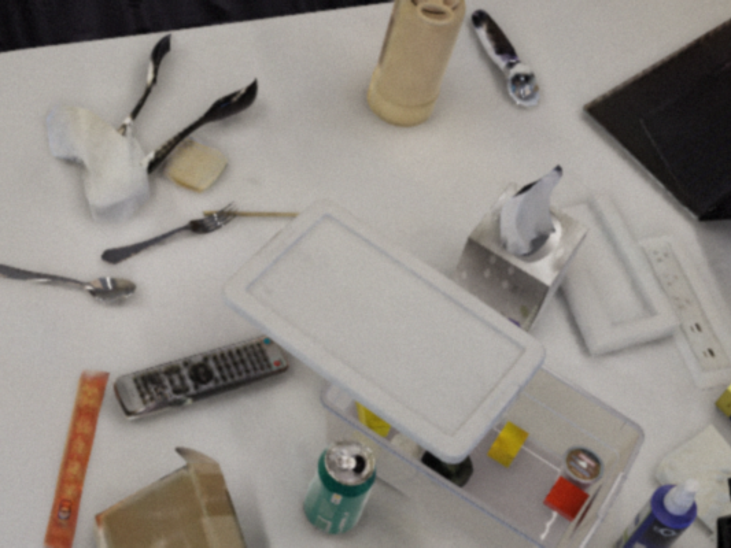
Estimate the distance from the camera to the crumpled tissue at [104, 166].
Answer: Close to 179 centimeters.
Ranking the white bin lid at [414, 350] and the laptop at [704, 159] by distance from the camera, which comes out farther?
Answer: My answer is the laptop.
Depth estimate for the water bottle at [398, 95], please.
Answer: It's 192 centimeters away.
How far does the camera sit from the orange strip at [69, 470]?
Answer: Around 159 centimeters.
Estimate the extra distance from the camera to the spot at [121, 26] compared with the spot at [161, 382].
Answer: About 132 centimeters further away.
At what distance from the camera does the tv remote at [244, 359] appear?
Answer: Close to 169 centimeters.
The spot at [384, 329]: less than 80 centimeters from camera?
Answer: No.
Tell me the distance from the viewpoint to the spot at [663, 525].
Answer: Its depth is about 155 centimeters.
